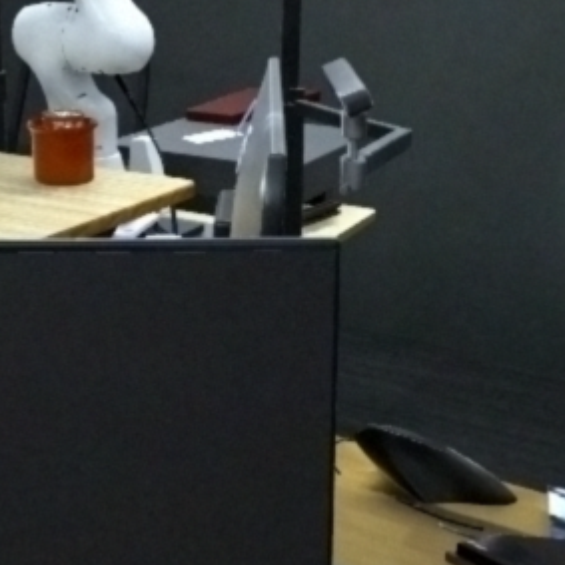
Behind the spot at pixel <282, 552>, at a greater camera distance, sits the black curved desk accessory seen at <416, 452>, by 57.7 cm.
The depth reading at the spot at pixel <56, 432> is 70.5 cm.
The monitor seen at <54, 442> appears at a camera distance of 70.7 cm.
